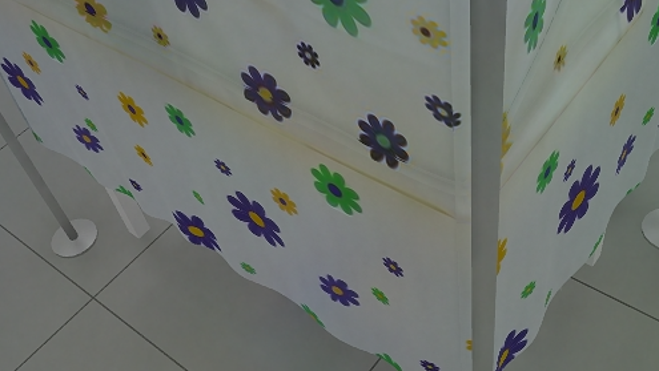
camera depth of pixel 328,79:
71.7 centimetres
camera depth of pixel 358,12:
62.1 centimetres
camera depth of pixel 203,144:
100.2 centimetres
